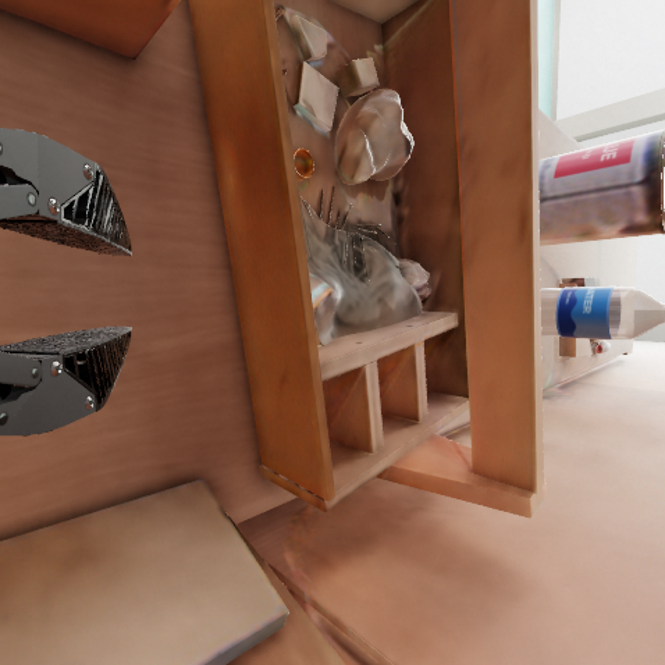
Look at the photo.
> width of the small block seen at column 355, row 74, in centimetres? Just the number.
4.1
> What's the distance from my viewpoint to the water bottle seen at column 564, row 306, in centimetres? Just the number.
60.2
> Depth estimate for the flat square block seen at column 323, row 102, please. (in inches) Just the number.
15.8
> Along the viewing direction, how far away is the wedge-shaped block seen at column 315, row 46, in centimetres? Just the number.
38.9
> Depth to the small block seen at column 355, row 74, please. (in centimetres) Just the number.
40.8
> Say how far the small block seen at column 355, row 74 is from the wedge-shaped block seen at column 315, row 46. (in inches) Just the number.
1.9
